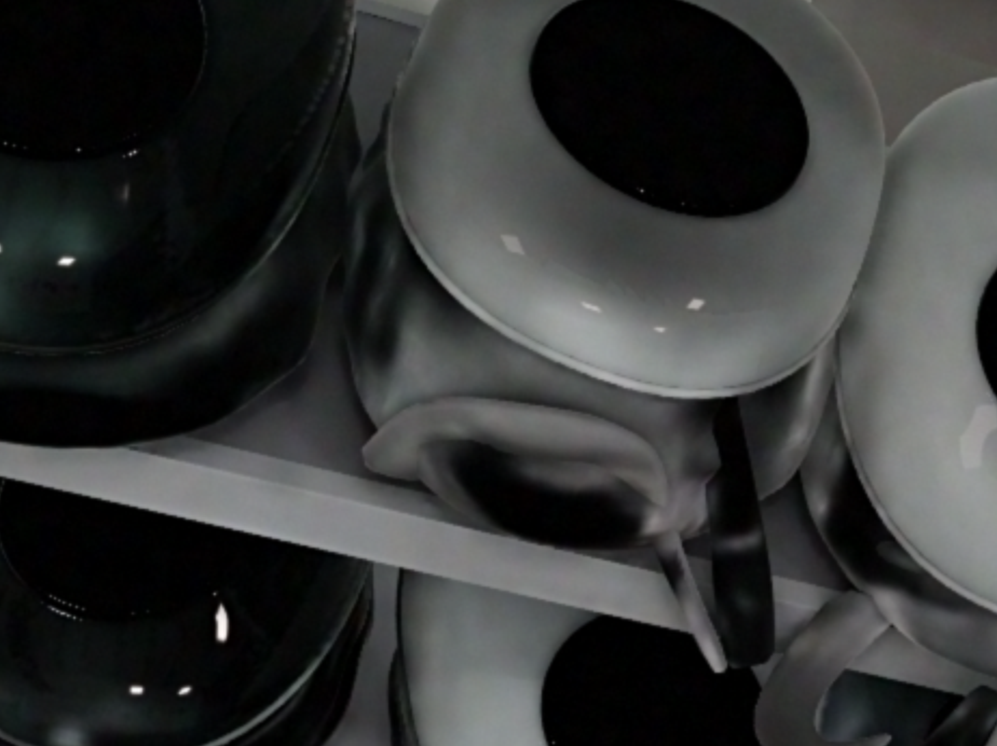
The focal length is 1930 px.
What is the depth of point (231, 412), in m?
1.181
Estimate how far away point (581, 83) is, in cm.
114.5
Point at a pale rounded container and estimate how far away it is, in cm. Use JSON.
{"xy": [568, 320], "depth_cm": 111.5}
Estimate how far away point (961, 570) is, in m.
1.207
